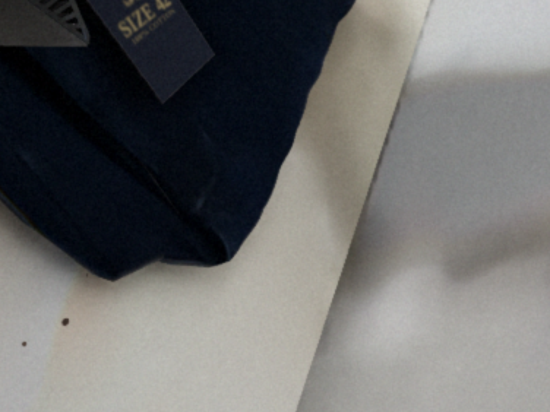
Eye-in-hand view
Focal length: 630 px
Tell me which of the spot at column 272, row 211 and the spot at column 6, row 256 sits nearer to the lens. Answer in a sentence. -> Pretty sure it's the spot at column 6, row 256.
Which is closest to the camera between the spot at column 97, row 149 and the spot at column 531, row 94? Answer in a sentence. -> The spot at column 97, row 149 is nearer the lens.
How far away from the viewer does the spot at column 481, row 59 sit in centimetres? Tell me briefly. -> Looks like 54.1 centimeters.
